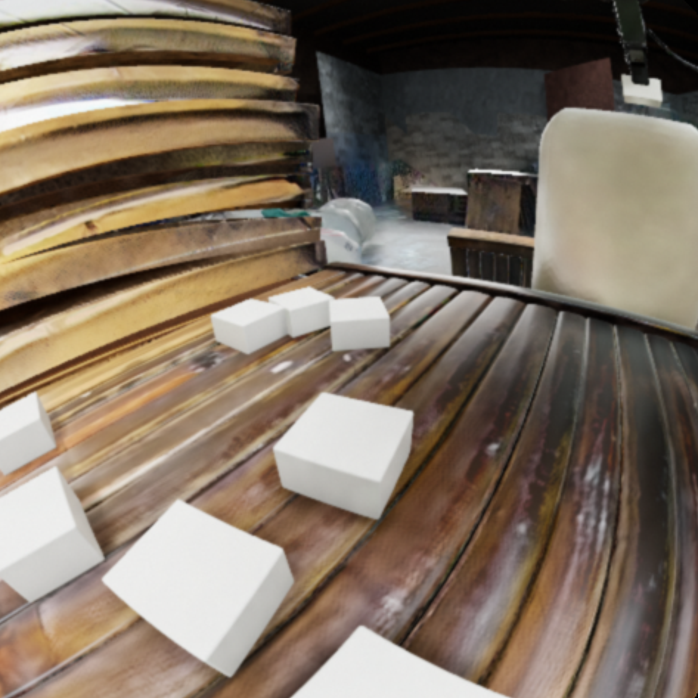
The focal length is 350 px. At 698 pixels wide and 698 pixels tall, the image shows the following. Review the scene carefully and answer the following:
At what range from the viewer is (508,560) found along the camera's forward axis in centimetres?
10.8

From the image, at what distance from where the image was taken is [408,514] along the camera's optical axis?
13.5 cm

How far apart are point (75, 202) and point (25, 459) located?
9.54 inches

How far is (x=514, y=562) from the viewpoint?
0.107 m

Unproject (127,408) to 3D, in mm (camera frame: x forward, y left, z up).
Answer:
(210, 155, -42)

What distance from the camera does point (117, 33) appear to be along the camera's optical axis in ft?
0.621

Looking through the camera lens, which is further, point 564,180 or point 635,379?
point 564,180

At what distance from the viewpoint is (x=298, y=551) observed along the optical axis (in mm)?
120

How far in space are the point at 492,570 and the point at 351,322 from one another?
19.1 centimetres

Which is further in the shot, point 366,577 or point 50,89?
point 50,89

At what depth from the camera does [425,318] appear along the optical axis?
1.075 feet

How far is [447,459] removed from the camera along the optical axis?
6.38 inches

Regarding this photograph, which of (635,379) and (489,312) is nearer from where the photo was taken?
(635,379)

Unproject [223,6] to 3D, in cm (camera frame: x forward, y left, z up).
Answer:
(26.5, 14.3, 42.9)

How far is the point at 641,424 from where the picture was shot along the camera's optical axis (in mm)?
163

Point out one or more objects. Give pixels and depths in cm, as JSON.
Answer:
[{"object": "cream container", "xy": [632, 179], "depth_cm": 24.8}, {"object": "white block", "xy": [16, 444], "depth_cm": 14.2}]

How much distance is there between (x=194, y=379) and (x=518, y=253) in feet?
2.192

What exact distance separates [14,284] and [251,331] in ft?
0.761
